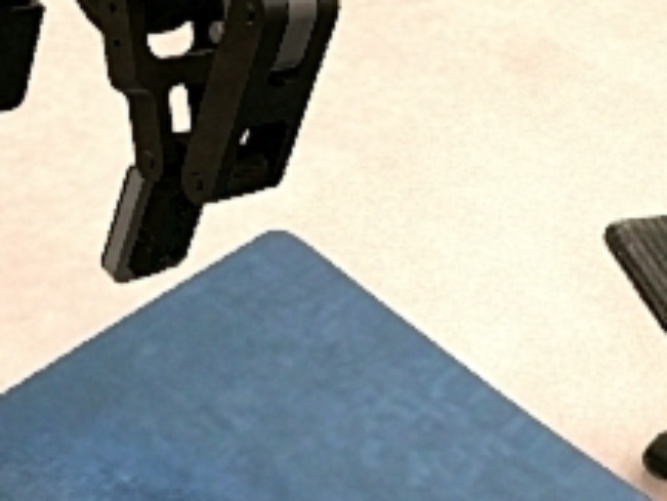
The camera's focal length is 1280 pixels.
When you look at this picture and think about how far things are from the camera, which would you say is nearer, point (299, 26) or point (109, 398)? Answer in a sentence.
Of point (109, 398) and point (299, 26), the one nearer the lens is point (299, 26).
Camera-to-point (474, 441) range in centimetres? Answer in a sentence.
The distance between the lens and point (474, 441) is 65.1 cm.
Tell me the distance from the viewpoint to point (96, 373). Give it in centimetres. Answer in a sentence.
From the lens, point (96, 373) is about 65.1 cm away.
